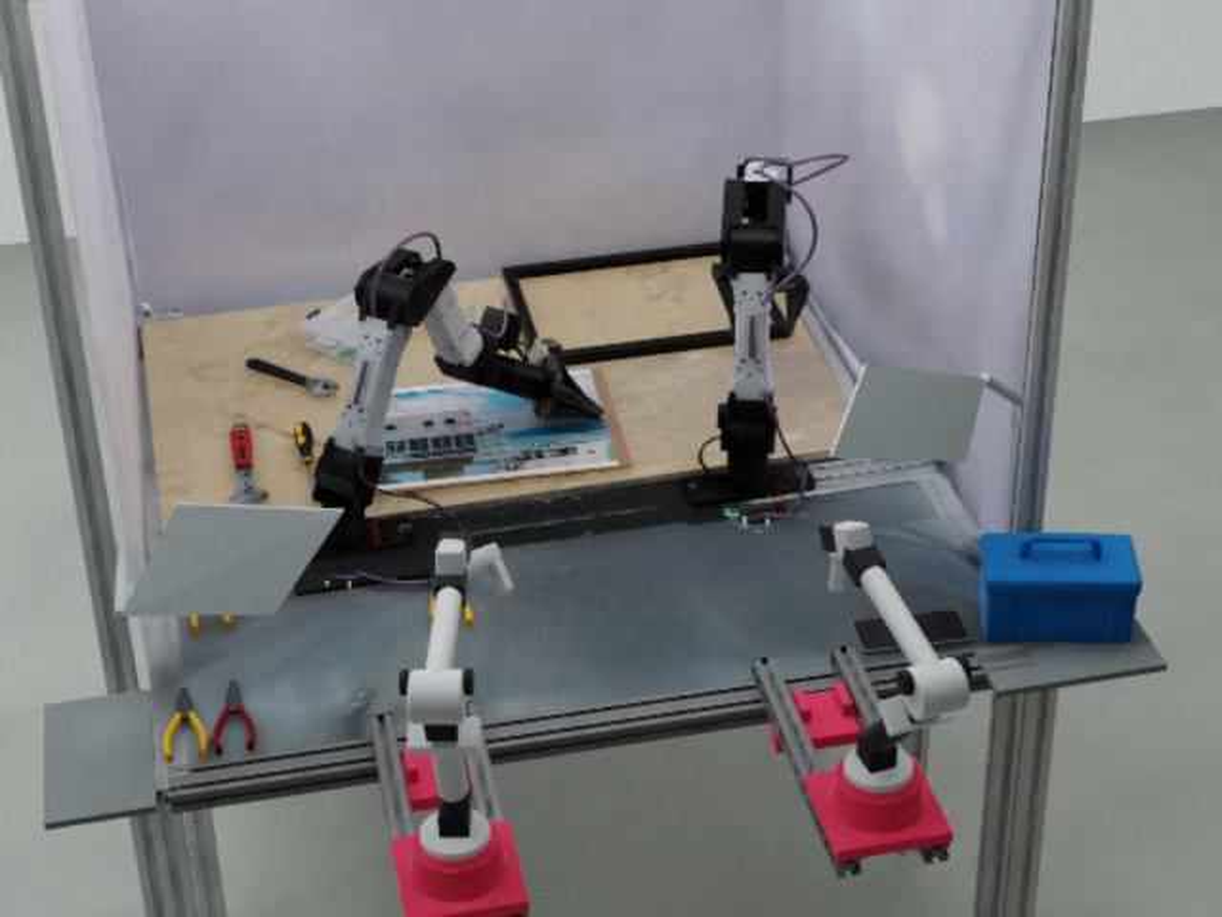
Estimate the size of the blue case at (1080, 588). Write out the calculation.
True size ≈ 21.5 cm
Edge pixels: (979, 588), (1141, 588)
Size in pixels = 1141 - 979 = 162 px
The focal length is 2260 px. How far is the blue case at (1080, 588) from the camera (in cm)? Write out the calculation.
Depth = focal length × true size / size in pixels = 2260 × 21.5 / 162 = 299.9 cm
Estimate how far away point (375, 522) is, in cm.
331.1
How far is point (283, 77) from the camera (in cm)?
377.2
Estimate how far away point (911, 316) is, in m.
3.527
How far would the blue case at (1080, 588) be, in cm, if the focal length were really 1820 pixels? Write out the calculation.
Depth = focal length × true size / size in pixels = 1820 × 21.5 / 162 = 241.5 cm
